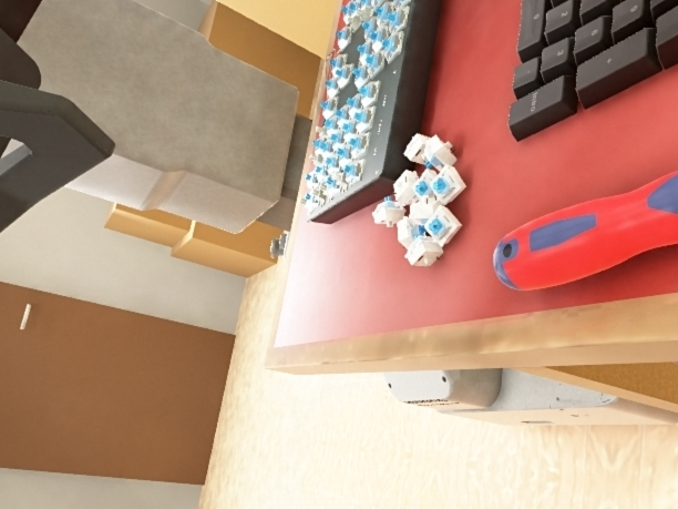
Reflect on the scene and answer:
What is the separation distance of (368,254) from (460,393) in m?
0.698

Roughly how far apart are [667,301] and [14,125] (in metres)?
0.186

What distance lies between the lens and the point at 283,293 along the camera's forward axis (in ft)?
1.709

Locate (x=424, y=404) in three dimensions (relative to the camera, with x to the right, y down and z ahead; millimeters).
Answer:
(172, 297, 1127)

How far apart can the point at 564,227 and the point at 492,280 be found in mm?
72

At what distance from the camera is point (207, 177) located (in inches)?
27.98

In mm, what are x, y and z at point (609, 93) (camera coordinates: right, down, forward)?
(112, -66, 236)

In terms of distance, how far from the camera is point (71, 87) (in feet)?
2.166

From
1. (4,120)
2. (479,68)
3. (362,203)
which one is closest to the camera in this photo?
(4,120)

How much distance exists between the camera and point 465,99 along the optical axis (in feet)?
1.122

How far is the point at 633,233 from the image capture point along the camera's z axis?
183mm

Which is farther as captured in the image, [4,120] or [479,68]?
[479,68]

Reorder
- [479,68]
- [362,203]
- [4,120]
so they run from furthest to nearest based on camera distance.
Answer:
[362,203], [479,68], [4,120]

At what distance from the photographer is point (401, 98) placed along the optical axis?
0.373 m

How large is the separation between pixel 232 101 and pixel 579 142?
56.2 cm

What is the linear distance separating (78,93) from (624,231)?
0.615m

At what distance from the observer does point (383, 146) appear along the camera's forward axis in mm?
365

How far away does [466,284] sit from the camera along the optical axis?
287 millimetres

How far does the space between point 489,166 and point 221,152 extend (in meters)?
0.474

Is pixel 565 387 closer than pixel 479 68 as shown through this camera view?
No

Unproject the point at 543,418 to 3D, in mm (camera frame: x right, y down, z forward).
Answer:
(392, 314, 1057)

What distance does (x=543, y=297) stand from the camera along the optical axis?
237 mm
